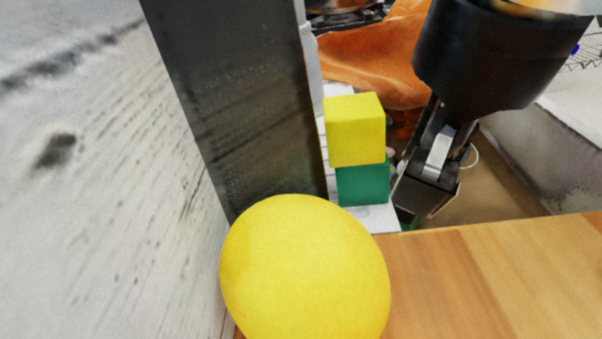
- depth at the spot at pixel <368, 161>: 0.17m
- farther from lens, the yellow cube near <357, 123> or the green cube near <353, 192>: The green cube
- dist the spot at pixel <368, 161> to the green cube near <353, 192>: 0.02m
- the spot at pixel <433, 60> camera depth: 0.18m
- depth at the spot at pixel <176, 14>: 0.10m
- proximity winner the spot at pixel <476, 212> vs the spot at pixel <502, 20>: The spot at pixel <502, 20>
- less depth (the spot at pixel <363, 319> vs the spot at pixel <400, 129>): The spot at pixel <363, 319>
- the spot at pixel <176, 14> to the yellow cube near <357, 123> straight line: 0.09m
